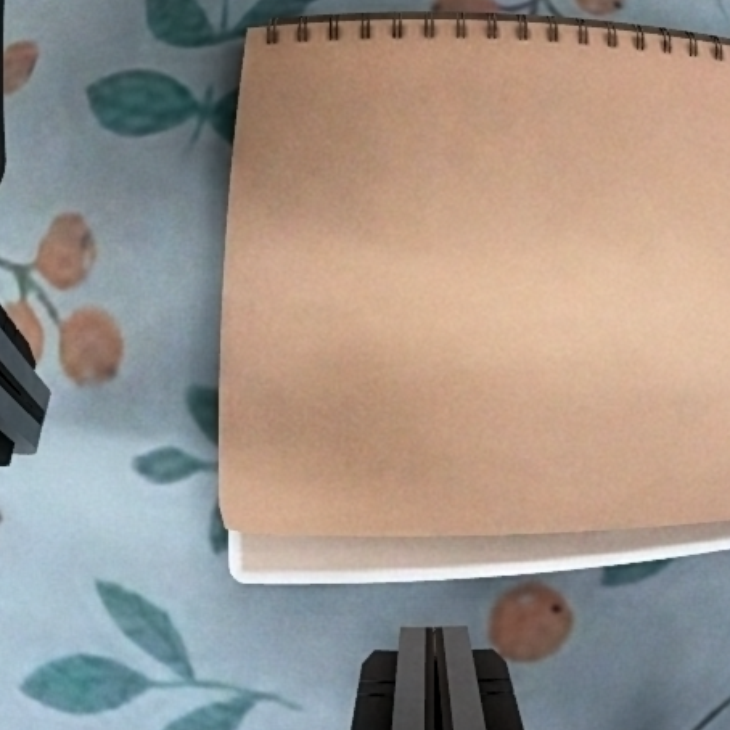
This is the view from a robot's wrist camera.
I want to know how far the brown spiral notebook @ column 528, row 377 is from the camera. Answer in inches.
Estimated at 5.6 in.
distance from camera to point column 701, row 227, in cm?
Somewhere near 14.2 cm.
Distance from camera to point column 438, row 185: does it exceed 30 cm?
Nope
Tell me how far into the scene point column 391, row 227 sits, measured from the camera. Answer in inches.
The depth is 5.8 in.
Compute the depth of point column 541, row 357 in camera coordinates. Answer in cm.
The camera is 14.2 cm from point column 541, row 357.
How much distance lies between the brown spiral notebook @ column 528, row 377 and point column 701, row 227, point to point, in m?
Just about 0.062 m.
